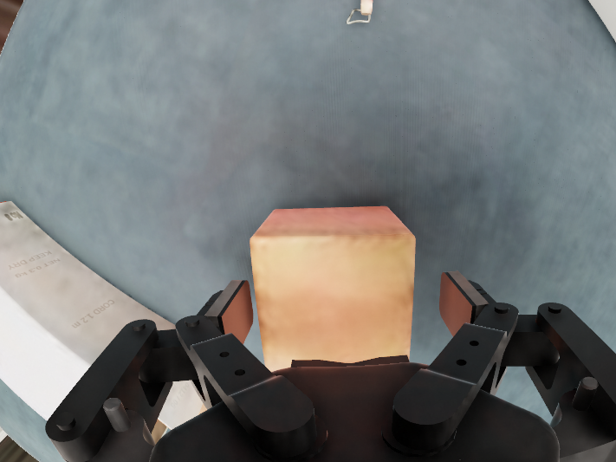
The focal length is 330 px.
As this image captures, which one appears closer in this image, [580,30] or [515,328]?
[515,328]

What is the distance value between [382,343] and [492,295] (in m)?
0.113

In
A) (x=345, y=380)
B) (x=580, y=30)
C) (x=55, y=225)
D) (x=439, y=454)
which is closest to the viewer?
(x=439, y=454)

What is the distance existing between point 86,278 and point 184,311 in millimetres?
78

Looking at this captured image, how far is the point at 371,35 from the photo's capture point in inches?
6.75

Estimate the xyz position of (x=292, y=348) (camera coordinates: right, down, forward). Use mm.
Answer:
(-8, 54, 146)

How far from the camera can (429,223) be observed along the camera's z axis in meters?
0.196

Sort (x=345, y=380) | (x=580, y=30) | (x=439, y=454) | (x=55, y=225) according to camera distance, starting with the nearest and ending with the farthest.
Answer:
(x=439, y=454) < (x=345, y=380) < (x=580, y=30) < (x=55, y=225)

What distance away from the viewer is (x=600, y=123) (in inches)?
6.69

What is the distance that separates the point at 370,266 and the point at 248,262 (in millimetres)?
98

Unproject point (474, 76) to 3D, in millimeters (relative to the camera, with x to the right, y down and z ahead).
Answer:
(102, -95, 172)

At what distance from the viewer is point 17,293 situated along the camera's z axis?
15.1 centimetres

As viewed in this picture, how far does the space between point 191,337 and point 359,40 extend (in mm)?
177

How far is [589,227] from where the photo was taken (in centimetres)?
18.9

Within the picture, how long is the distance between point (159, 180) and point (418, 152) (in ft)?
0.537

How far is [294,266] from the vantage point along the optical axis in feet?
0.447

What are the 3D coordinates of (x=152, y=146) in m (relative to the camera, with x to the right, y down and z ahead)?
(-0.102, -0.052, 0.195)

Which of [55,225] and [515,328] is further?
[55,225]

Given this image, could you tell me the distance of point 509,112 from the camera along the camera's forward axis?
6.92 inches

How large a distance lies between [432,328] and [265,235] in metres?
0.144

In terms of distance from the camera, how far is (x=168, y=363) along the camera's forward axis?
0.098 metres

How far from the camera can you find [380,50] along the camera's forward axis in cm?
17.3

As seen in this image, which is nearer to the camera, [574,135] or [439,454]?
[439,454]
